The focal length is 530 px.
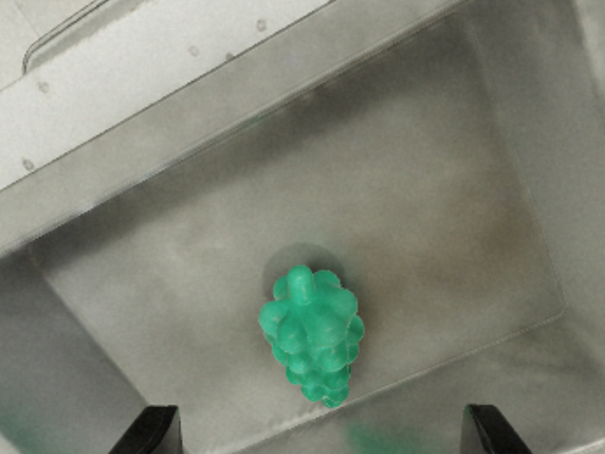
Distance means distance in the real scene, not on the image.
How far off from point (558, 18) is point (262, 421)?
0.710 feet

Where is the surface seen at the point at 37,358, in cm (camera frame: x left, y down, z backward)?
(10.9, 5.6, -21.9)

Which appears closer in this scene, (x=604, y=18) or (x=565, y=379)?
(x=604, y=18)

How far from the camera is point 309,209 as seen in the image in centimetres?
22.7

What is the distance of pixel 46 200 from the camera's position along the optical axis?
0.520ft

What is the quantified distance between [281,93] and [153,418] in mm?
89

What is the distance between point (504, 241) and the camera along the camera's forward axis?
0.751 feet

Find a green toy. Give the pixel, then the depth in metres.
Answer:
(318, 328), 0.200 metres

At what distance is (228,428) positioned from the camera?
0.874 ft

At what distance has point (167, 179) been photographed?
22.5 centimetres

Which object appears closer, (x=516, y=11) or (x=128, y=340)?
(x=516, y=11)

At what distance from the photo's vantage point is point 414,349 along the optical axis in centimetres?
24.8

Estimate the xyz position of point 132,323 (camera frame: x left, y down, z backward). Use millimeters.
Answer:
(79, 47, -248)

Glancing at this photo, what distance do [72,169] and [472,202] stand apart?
15.4 cm

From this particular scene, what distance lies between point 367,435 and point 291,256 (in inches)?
3.60

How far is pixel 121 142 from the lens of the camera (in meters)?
0.152

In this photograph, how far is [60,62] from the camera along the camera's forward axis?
14.8 centimetres
